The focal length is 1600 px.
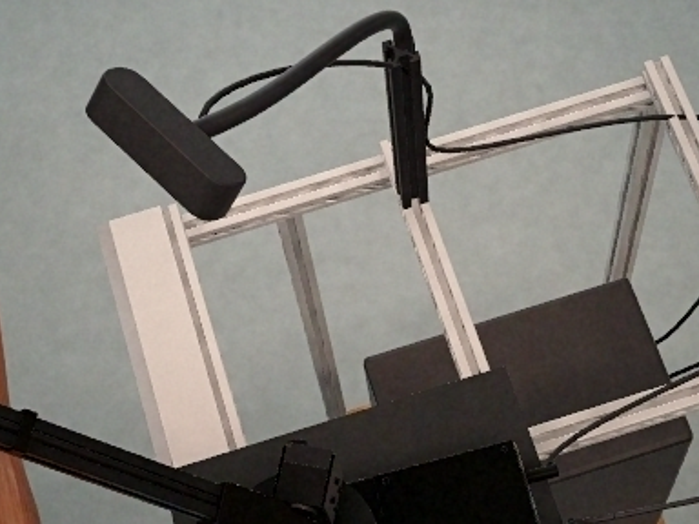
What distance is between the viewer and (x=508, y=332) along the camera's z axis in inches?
55.60

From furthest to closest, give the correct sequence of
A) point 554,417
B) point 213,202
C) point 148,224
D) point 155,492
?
1. point 554,417
2. point 148,224
3. point 155,492
4. point 213,202

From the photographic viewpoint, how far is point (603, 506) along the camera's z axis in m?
1.486

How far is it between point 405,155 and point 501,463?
0.727 ft

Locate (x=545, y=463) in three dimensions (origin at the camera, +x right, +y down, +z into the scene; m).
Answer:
(0.167, 0.171, 1.362)

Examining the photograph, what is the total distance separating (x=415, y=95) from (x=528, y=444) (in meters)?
0.252

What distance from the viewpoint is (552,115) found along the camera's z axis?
122.7cm

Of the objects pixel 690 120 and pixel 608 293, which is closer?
pixel 690 120

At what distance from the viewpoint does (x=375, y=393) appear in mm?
1399

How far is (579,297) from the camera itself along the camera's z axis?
1421mm

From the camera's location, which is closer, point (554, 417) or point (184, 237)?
point (184, 237)

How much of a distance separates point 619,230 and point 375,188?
326 millimetres

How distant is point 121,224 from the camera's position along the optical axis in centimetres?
118.1

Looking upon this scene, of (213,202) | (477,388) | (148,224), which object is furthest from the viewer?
(148,224)

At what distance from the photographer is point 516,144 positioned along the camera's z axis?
1.227 meters

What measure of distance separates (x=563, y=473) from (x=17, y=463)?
472 millimetres

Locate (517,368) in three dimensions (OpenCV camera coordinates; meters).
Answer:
(0.147, 0.093, 1.398)

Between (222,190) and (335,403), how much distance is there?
869mm

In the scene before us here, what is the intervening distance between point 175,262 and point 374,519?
27.5 centimetres

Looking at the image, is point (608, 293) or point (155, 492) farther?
point (608, 293)

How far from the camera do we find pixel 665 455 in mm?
1386

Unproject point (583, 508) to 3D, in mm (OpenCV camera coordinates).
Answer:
(215, 227, 1469)

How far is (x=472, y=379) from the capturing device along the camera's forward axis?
3.643ft
